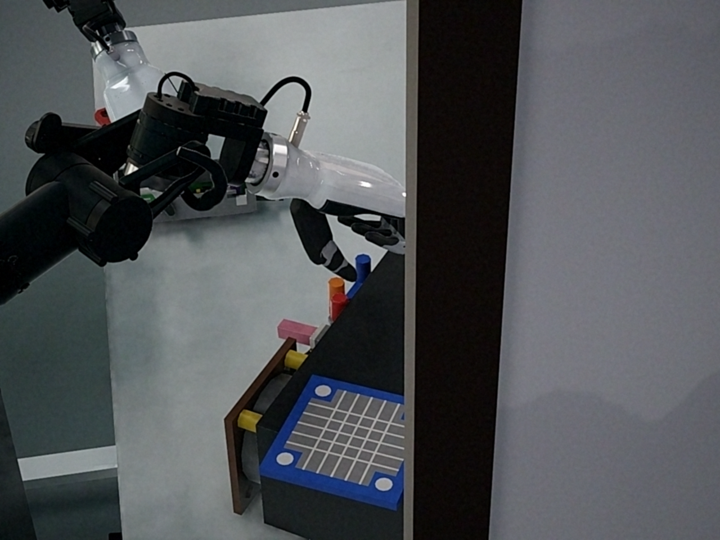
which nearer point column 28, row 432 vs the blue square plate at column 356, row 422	The blue square plate at column 356, row 422.
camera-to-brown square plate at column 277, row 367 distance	4.0 feet.
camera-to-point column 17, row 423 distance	8.3 feet.
